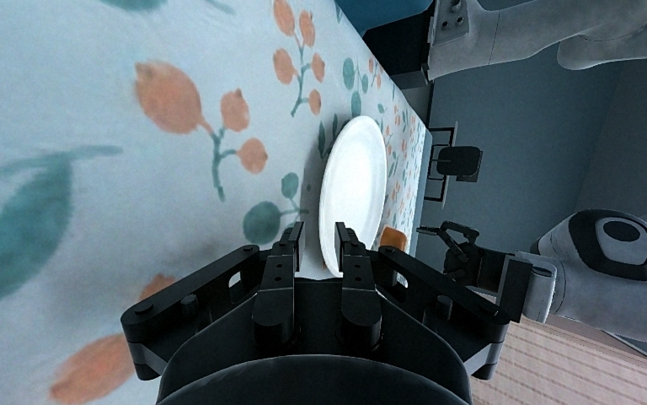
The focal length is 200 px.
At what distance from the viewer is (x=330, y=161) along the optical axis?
0.605 ft

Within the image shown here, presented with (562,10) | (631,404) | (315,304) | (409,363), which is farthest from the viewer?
(631,404)

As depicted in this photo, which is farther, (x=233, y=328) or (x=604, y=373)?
(x=604, y=373)

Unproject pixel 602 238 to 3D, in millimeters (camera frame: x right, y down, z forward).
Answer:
(399, 51, 291)

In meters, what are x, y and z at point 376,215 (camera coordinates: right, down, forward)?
(0.090, 0.022, 0.346)

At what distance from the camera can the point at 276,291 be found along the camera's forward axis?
0.224 ft

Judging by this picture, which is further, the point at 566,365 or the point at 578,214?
the point at 566,365

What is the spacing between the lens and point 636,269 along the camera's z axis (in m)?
0.27

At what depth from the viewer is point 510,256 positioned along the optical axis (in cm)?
30.7

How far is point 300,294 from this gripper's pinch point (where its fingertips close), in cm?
7.8

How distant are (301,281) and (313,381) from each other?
6.4 cm

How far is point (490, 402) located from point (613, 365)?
0.55 metres

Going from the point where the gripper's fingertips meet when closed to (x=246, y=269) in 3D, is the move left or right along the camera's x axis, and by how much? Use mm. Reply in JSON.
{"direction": "left", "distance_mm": 38}

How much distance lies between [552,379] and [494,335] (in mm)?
1432

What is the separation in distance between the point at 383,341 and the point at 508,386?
4.533ft

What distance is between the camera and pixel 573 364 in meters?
0.90

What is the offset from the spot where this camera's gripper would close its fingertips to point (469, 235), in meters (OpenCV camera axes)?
(0.276, 0.036, 0.224)

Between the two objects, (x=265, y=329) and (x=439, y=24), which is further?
(x=439, y=24)

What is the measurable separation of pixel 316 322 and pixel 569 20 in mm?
724

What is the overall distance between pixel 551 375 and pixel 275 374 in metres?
1.51

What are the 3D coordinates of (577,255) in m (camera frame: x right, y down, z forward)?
(0.382, 0.079, 0.306)

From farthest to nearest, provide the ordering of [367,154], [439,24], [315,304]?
[439,24]
[367,154]
[315,304]

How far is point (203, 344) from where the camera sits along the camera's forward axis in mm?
59

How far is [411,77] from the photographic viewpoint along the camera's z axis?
0.60 m

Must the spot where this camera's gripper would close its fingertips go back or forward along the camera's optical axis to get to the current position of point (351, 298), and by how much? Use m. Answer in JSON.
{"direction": "back", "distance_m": 0.091}

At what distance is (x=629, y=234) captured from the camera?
28.2cm

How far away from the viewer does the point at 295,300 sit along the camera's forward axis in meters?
0.08
